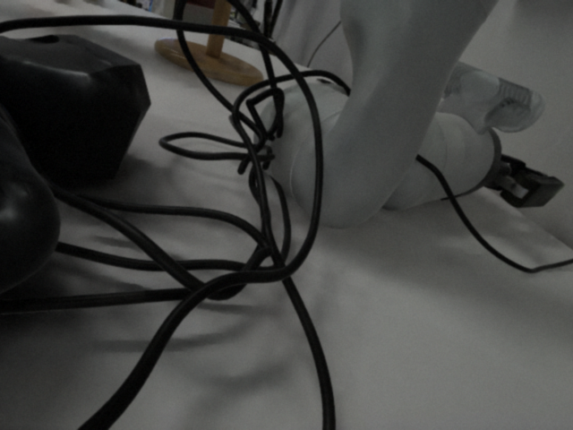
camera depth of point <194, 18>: 127 cm
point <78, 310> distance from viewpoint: 9 cm
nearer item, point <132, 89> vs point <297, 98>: point <132, 89>
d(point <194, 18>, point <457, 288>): 148 cm
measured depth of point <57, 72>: 11 cm
